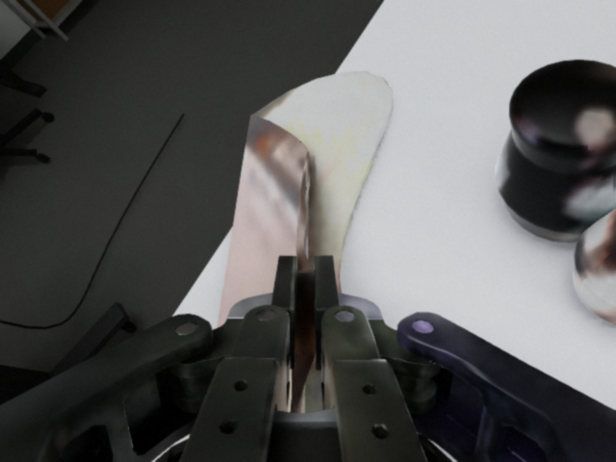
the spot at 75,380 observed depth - 3 inches
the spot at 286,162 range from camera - 10 inches
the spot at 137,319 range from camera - 45 inches
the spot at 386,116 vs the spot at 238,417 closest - The spot at 238,417
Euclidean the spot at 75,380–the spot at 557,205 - 7 inches
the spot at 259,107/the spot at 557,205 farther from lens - The spot at 259,107
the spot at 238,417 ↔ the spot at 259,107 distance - 57 inches
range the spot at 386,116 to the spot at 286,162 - 3 inches
